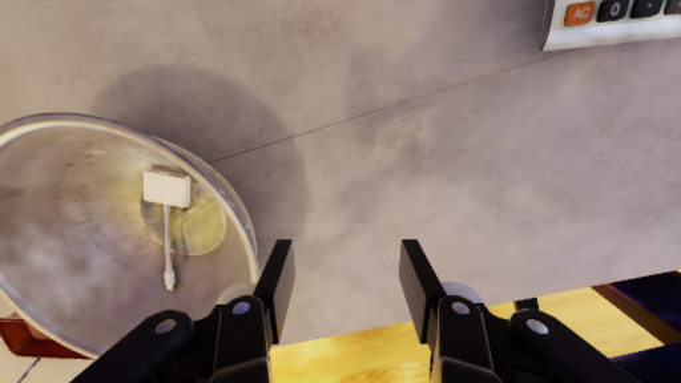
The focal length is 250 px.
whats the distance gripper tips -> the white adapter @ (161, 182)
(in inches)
Approximately 7 inches
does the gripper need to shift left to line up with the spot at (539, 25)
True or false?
False
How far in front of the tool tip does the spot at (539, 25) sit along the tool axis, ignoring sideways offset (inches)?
Approximately 4 inches
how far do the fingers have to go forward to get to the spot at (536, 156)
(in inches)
Approximately 4 inches
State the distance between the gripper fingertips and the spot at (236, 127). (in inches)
Approximately 6 inches
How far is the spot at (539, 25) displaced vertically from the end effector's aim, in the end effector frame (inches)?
Up 5 inches
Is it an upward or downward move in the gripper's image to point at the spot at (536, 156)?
Up
